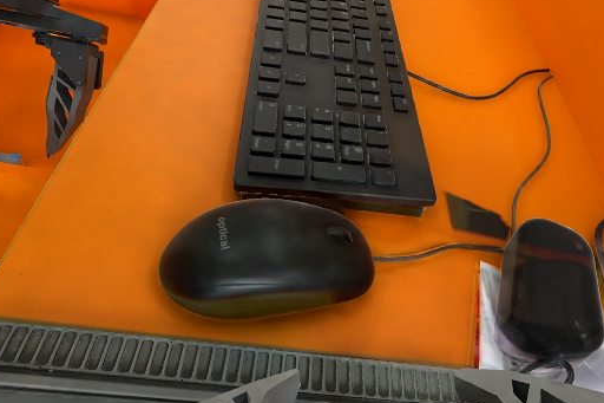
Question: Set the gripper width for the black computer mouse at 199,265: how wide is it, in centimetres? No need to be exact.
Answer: 6 cm.

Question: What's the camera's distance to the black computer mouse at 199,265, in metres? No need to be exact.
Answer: 0.23 m.

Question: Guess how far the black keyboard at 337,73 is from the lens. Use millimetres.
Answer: 379 mm.

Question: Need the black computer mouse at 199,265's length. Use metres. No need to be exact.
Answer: 0.11 m.

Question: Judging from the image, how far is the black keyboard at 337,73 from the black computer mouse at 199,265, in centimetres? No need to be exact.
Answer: 21 cm.

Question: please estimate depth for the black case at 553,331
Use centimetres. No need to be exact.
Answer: 24 cm.

